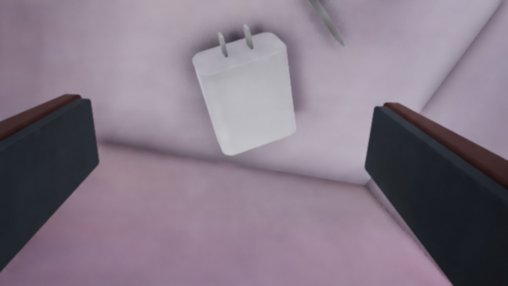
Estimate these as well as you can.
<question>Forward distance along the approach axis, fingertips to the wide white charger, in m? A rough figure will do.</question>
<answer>0.06 metres</answer>
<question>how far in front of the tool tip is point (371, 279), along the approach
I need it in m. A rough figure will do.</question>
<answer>0.04 metres</answer>
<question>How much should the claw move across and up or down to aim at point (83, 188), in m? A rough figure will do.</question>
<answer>0.07 metres left / 0.04 metres down</answer>
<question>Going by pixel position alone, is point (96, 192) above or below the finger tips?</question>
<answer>below</answer>
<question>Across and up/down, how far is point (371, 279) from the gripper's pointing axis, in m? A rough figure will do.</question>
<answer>0.07 metres right / 0.10 metres down</answer>
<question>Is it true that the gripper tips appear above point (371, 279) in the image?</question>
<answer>yes</answer>
